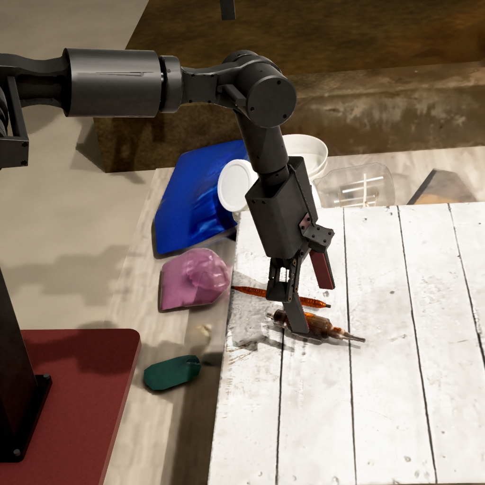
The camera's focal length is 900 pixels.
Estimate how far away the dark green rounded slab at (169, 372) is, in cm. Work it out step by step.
Actual size ≈ 10.5 cm
Edges: (144, 381), (199, 363)
Size in pixels = √((199 - 144)² + (381 - 363)²) = 58 px
Distance from the camera = focal length · actual size / size in pixels = 900 · 10.5 / 58 = 162.9 cm
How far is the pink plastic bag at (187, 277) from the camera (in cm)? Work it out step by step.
Actual size ≈ 13.8 cm
Edges: (161, 281), (228, 272)
Size in pixels = √((228 - 161)² + (281 - 272)²) = 68 px
Distance from the camera = focal length · actual size / size in pixels = 900 · 13.8 / 68 = 182.6 cm
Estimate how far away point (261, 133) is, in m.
1.059
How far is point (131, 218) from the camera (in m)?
2.108
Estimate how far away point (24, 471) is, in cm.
145.1
